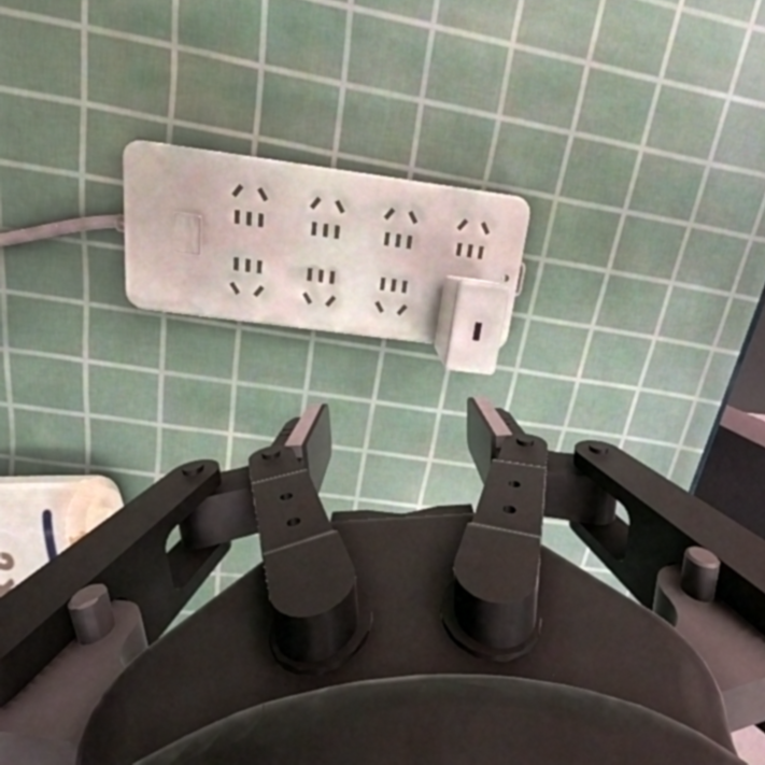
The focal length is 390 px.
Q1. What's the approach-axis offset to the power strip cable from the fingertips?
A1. 105 millimetres

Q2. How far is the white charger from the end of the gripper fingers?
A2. 62 millimetres

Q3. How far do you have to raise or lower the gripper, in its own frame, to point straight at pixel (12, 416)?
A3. Down 41 millimetres

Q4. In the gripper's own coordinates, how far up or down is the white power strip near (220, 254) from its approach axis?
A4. Up 65 millimetres

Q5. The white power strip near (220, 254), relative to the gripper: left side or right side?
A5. Left

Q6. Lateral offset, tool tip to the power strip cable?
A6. Left 165 millimetres

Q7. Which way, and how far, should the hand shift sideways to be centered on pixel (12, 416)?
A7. Left 258 millimetres

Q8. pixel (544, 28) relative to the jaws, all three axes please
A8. Right 89 millimetres, up 194 millimetres, forward 124 millimetres

